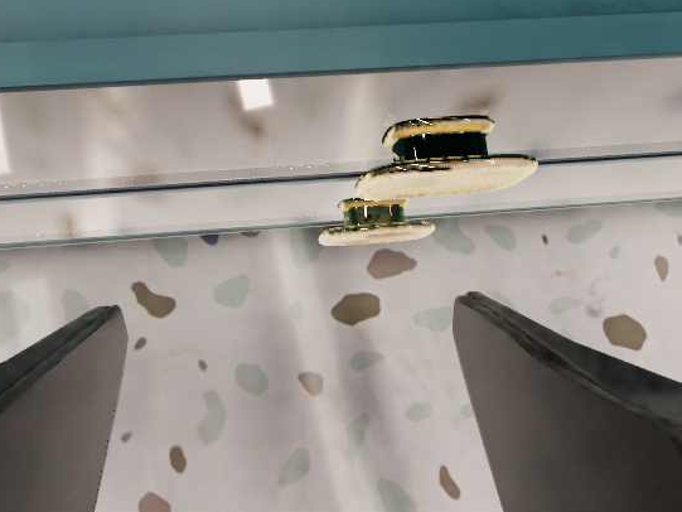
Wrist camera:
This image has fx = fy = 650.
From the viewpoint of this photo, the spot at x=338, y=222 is 0.261 m away.
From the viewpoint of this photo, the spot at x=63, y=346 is 0.113 m away.
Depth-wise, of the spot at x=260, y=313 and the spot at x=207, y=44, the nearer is the spot at x=207, y=44.
